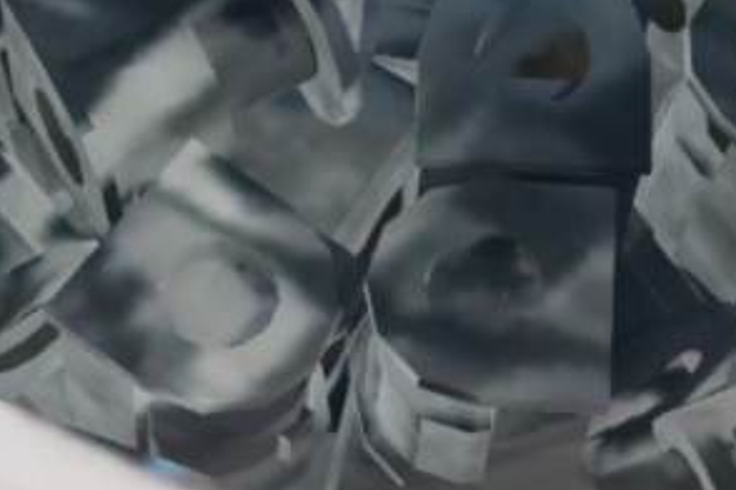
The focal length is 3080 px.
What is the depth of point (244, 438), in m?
0.371
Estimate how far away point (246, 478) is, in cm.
38.3
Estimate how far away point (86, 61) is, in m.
0.383
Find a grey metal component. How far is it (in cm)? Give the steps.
Position in the image: (514, 363)
Edges: (370, 336), (610, 352)
Apparent size = sqrt((610 - 370)^2 + (352 - 336)^2) = 241 px
Actual size: about 2.8 cm
Distance from the camera = focal length * actual size / apparent size = 3080 * 2.8 / 241 = 35.8 cm
